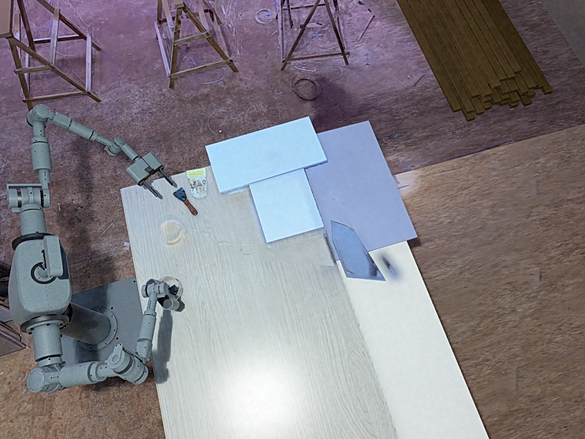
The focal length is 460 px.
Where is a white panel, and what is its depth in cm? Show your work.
Pixel: (239, 157)
Opposite edges: (212, 169), (317, 138)
Size in the image = sqrt((317 - 212)^2 + (169 - 138)^2) = 109 px
Physical size: about 58.7 cm
Depth = focal length * physical size / size in the image = 460 * 58.7 / 109 = 247.7 cm
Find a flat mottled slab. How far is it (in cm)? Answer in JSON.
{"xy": [200, 191], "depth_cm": 238.4}
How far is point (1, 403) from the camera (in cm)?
289.0
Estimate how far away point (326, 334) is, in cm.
213.0
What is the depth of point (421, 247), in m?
3.301
